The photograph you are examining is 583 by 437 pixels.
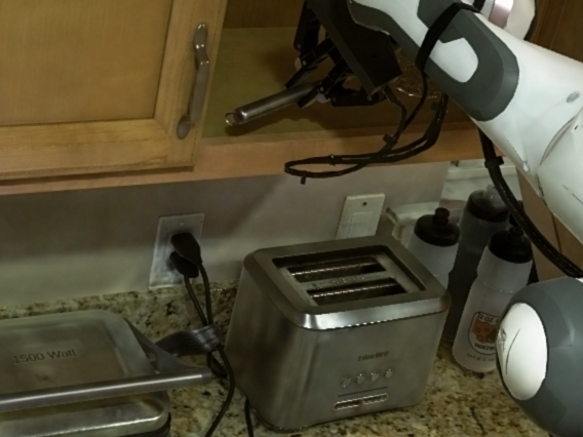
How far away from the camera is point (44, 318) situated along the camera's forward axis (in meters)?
1.768

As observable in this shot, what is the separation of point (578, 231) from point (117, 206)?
937mm

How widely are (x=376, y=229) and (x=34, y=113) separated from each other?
2.791ft

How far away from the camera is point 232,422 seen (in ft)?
6.205

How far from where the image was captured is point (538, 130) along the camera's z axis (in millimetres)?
1052

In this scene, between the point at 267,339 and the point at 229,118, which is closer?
the point at 229,118

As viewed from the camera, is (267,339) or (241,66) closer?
(241,66)

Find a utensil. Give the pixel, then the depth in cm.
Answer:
(242, 116), 142.9 cm

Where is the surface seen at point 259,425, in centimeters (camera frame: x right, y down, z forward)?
(-4.4, 28.4, 189.7)

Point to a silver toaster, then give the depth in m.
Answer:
[313, 307], 1.813 m

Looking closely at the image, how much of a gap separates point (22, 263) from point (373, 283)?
0.485m

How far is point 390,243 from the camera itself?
1.993 meters

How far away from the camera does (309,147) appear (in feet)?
5.033

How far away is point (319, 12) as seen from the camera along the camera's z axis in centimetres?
132.5

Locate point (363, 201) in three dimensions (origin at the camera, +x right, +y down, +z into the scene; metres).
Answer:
(0.106, -0.025, 2.040)

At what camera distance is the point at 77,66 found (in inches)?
52.14

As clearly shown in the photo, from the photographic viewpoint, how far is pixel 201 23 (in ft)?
4.430

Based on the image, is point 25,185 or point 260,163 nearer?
point 25,185

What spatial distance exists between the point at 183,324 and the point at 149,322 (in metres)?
0.056
